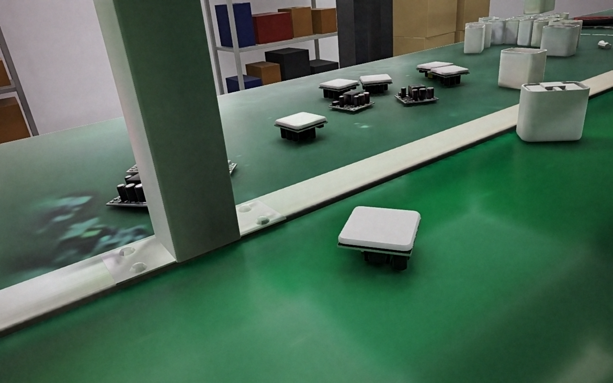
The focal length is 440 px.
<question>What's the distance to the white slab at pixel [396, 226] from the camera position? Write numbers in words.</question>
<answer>two hundred twenty-three millimetres</answer>
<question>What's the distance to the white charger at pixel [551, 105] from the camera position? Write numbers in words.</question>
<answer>three hundred forty-seven millimetres</answer>
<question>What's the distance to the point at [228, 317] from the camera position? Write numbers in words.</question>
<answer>two hundred three millimetres</answer>
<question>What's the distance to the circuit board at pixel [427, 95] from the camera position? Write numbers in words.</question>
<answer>five hundred two millimetres</answer>
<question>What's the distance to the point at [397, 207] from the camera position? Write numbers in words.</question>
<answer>two hundred eighty-five millimetres</answer>
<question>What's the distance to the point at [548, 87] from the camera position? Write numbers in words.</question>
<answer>three hundred fifty-three millimetres</answer>
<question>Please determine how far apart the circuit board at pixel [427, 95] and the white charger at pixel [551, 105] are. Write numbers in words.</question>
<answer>one hundred seventy millimetres</answer>
